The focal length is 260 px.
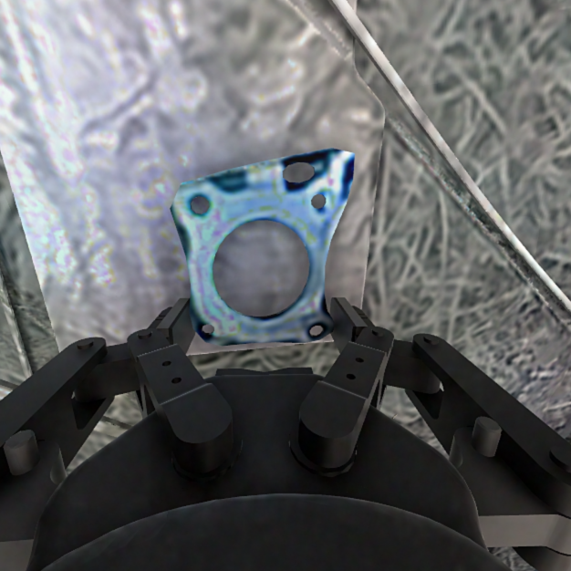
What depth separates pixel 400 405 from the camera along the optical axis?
22.1 centimetres

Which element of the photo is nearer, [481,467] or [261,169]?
[481,467]

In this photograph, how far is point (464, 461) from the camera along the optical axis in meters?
0.068

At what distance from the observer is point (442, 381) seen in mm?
90

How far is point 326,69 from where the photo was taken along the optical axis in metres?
0.119

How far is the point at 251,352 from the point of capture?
199 mm

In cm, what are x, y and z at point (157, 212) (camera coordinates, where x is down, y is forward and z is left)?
(-4.0, 13.6, 6.9)

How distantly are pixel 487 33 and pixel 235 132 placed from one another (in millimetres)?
156

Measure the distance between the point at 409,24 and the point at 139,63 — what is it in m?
0.145

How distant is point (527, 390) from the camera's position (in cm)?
23.8

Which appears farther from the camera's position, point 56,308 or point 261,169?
point 56,308

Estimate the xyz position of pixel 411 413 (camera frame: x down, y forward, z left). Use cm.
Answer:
(10.0, 22.5, -10.0)

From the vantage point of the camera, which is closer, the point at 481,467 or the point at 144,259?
the point at 481,467

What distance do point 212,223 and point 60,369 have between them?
3.01 inches

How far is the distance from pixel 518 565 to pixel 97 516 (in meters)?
0.499

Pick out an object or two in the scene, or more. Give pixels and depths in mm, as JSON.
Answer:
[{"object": "metal gasket", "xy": [267, 189], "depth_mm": 119}]

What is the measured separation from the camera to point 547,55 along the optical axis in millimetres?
150

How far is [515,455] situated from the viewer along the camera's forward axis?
0.065 metres
